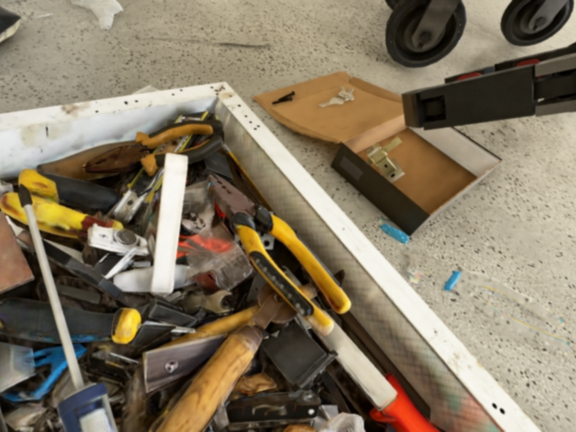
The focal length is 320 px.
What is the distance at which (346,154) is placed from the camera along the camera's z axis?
0.434m

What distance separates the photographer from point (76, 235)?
9.96 inches

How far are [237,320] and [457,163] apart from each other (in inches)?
17.93

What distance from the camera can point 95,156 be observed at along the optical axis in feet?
0.970

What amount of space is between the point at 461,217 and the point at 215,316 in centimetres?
37.3

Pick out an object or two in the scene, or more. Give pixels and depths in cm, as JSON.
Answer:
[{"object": "clear plastic packaging", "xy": [214, 260], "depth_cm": 26.6}, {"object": "blue plastic clip", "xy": [60, 365], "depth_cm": 19.9}]

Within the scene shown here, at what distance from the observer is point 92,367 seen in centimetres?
20.3

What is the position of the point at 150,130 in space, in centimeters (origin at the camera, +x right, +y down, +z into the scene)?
(-15.4, -9.5, 34.1)

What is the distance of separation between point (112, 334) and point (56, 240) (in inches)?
4.74

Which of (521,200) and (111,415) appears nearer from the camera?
(111,415)

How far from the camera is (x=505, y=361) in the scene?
1.137ft

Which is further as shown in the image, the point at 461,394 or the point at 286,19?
the point at 286,19

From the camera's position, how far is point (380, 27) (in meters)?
0.846

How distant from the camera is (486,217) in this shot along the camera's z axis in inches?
18.82

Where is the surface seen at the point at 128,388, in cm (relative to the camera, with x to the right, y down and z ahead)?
(-10.7, 11.6, 20.3)

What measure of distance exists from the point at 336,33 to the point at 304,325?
72.0 centimetres

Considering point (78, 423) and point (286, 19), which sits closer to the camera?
point (78, 423)

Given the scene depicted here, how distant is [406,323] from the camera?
0.249 m
